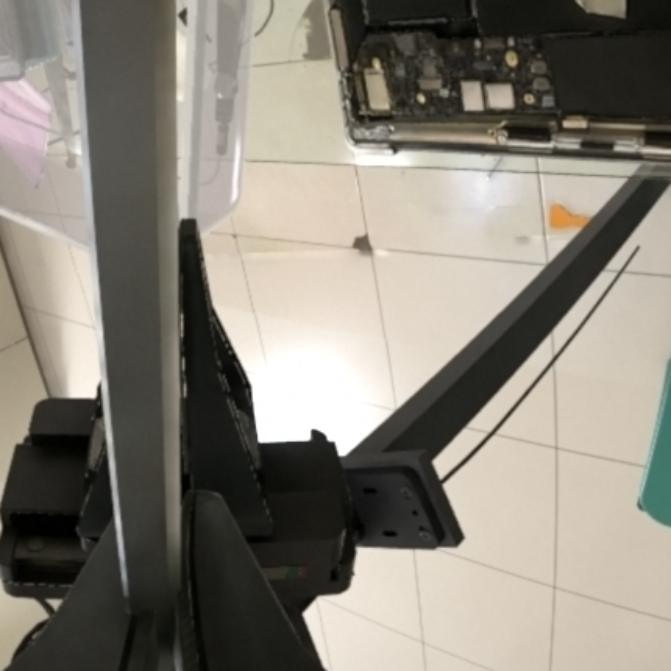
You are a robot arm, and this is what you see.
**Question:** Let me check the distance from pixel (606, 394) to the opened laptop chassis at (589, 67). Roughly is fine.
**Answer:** The straight-line distance between pixel (606, 394) and the opened laptop chassis at (589, 67) is 123 cm.

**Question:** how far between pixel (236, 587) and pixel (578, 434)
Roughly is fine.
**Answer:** Pixel (578, 434) lies at a distance from pixel (236, 587) of about 159 cm.

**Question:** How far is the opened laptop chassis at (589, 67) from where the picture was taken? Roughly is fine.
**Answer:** The scene depth at the opened laptop chassis at (589, 67) is 35 cm.

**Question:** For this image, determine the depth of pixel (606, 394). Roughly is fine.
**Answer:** In camera coordinates, pixel (606, 394) has a depth of 149 cm.

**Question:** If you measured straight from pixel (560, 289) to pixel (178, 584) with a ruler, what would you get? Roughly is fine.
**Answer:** The segment joining pixel (560, 289) and pixel (178, 584) has a length of 87 cm.

